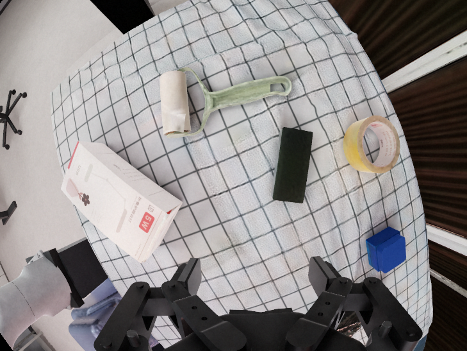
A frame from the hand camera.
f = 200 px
Query: How should I move — left/right, up/down — so the gripper aims at the lint roller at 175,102? Roughly is fine.
Result: 11cm to the left; 17cm up
Query: sideways + vertical offset from gripper axis to the whiteboard eraser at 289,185
Roughly is fine.
Result: 6cm to the right; 5cm up
Query: How far is pixel 93,172 laterally from where the fingertips are? Roughly is fine.
Result: 24cm to the left
Query: Estimate how far the blue block sits to the left or right of the gripper tips. Roughly is fine.
Result: 25cm to the right
Query: The yellow tape roll at 353,152 is to the right of the end effector, true?
Result: yes
Query: How far must the end effector travel sideways and vertically to aim directly at pixel 158,40? Roughly is fine.
Result: 18cm to the left; 32cm up
Query: I'd like to know the vertical offset, gripper frame, from my fingers' line to the blue block. Roughly is fine.
Result: 7cm down
